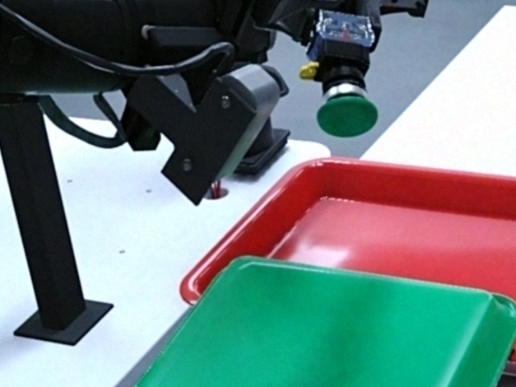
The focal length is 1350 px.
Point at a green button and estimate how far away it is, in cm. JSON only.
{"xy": [332, 44], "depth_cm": 82.9}
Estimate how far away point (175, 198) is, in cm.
126.7
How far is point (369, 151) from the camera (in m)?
1.303
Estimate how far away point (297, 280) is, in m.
0.988
